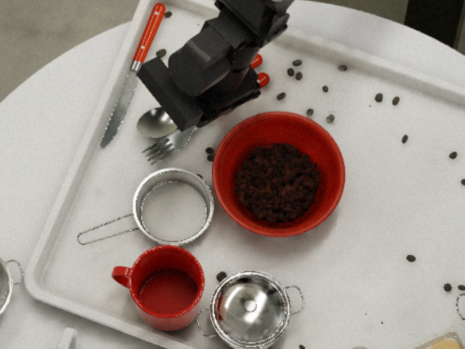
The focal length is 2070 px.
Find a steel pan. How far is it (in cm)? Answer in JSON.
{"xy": [159, 215], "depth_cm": 258.6}
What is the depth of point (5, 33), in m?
3.49
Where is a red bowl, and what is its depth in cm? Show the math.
Pixel: (227, 166)
Edge pixels: (212, 174), (345, 174)
Span in pixels = 345 - 212 = 133 px
Real span ≈ 16.3 cm
Depth = focal length * real span / span in pixels = 2070 * 16.3 / 133 = 253.7 cm
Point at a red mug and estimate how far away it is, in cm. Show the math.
Pixel: (179, 277)
Edge pixels: (136, 306), (198, 261)
Span in pixels = sqrt((198 - 136)^2 + (306 - 261)^2) = 77 px
Real span ≈ 9.2 cm
Depth = focal length * real span / span in pixels = 2070 * 9.2 / 77 = 247.3 cm
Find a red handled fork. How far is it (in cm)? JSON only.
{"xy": [176, 139], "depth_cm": 262.3}
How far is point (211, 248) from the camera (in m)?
2.57
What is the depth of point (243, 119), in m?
2.63
